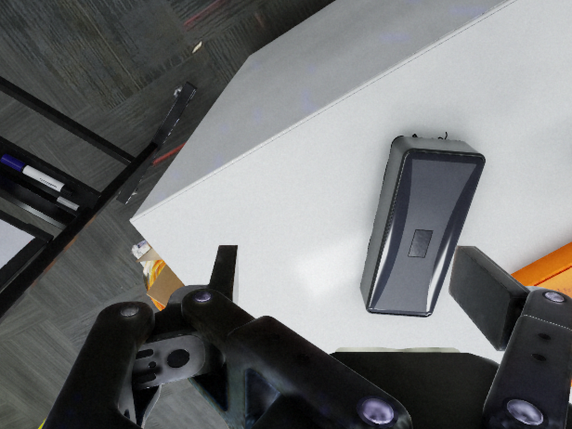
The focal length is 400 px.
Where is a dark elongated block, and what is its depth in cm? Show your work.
Position in the image: (400, 260)
Endpoints: (400, 315), (441, 138)
Apparent size = sqrt((441 - 400)^2 + (315 - 138)^2) = 182 px
Actual size: about 12.4 cm
Depth = focal length * actual size / apparent size = 400 * 12.4 / 182 = 27.3 cm
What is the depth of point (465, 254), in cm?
14.6
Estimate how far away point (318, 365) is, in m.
0.079
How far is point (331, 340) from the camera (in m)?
0.330
